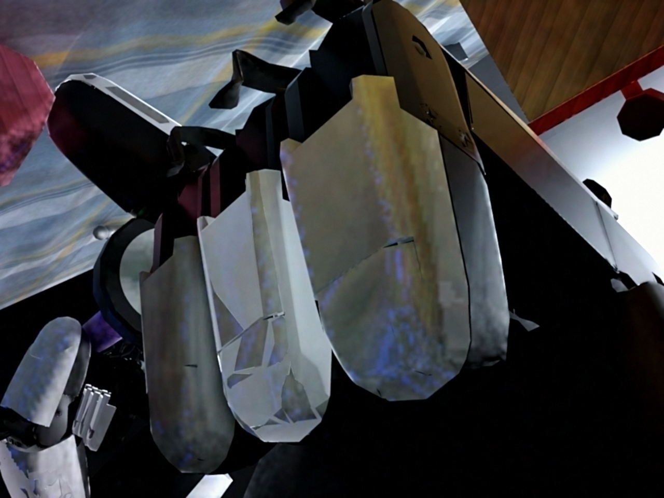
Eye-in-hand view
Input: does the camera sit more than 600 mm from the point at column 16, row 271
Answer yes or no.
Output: No
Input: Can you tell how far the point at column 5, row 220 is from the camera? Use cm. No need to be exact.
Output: The depth is 23 cm.
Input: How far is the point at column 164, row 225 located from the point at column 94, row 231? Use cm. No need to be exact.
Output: About 23 cm, straight-line.
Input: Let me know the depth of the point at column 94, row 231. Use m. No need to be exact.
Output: The depth is 0.31 m.
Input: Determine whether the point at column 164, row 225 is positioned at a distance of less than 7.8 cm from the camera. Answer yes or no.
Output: No
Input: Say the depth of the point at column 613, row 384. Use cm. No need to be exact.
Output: Roughly 7 cm from the viewpoint.
